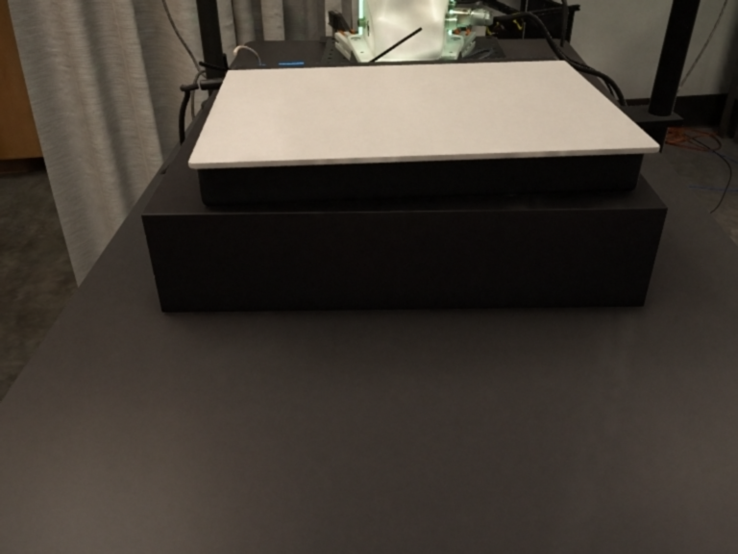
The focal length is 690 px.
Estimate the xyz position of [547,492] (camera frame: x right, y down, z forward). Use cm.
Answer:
(10.7, 12.9, 41.5)

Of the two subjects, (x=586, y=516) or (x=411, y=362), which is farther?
(x=411, y=362)

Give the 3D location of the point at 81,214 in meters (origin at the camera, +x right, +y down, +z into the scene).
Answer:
(-0.698, -0.150, 1.677)

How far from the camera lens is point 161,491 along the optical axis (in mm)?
419

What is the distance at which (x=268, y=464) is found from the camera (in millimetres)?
437

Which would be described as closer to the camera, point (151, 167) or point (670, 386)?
point (670, 386)

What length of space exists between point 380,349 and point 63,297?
181.3 centimetres

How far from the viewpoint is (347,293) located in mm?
564

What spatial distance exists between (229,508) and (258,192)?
23.1 centimetres

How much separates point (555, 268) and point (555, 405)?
122 mm

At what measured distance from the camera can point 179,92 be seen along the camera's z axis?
5.031ft

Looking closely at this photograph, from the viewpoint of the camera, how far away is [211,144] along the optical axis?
516mm

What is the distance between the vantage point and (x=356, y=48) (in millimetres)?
1063

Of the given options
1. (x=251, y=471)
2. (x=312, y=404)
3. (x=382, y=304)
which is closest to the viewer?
(x=251, y=471)

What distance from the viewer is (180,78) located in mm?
1499

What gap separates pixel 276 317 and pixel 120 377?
5.05 inches

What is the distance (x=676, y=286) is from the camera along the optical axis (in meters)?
0.599
